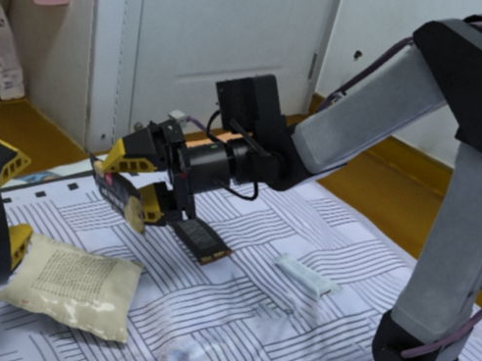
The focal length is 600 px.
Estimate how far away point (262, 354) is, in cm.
73.0
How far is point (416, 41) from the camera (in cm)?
47.8
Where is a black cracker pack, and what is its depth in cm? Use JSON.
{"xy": [123, 197], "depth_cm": 67.6}
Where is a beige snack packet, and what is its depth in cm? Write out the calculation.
Pixel: (72, 300)
Opposite edges: (17, 270), (130, 303)
Size in pixels = √((130 - 17)² + (303 - 270)²) = 118 px
Actual size ≈ 14.9 cm
Distance = focal length · actual size / size in pixels = 600 · 14.9 / 118 = 75.8 cm
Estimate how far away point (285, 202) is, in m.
1.026
